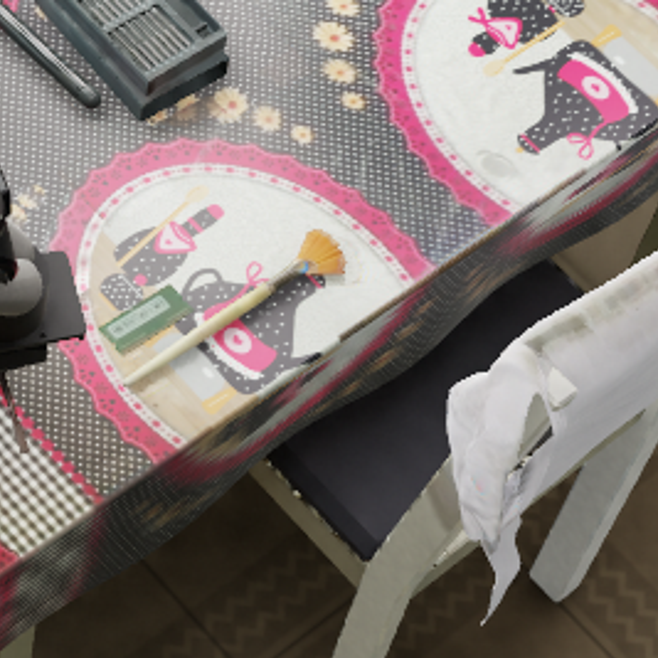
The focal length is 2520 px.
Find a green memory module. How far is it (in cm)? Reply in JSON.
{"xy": [146, 324], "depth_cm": 190.9}
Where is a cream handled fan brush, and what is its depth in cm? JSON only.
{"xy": [329, 257], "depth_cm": 195.5}
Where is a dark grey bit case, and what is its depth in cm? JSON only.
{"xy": [104, 65], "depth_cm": 200.1}
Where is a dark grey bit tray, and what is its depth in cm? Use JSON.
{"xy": [193, 28], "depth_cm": 202.4}
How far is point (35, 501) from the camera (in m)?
1.82
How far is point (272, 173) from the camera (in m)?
2.00
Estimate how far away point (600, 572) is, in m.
2.70
